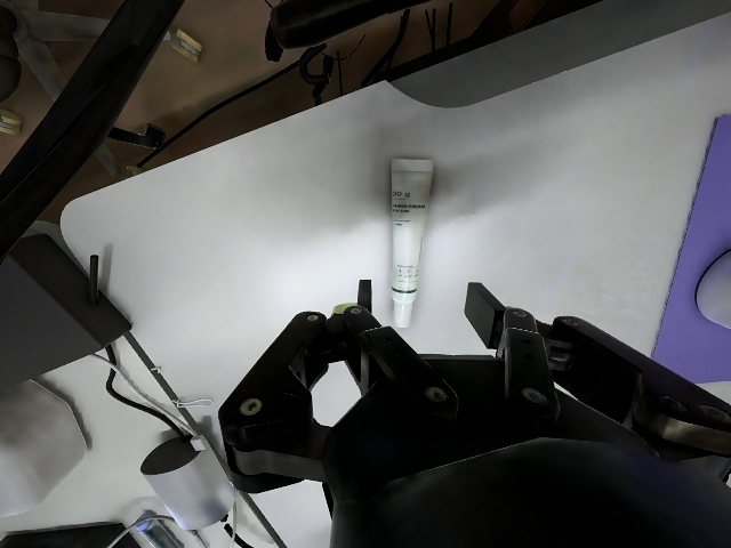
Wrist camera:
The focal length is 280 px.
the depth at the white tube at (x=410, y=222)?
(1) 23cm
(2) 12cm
(1)
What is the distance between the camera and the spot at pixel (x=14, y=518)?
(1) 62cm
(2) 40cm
(2)
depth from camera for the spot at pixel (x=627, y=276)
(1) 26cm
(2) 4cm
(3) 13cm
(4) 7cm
(1)
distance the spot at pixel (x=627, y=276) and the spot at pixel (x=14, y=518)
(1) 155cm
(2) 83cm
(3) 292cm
(2)
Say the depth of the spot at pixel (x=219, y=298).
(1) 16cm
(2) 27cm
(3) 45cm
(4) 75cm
(2)
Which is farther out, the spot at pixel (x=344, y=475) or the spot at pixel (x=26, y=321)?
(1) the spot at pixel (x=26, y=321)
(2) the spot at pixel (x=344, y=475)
(1)
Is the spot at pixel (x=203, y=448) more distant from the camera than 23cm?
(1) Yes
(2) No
(1)
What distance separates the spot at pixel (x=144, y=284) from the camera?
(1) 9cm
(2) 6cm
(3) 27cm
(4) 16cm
(3)
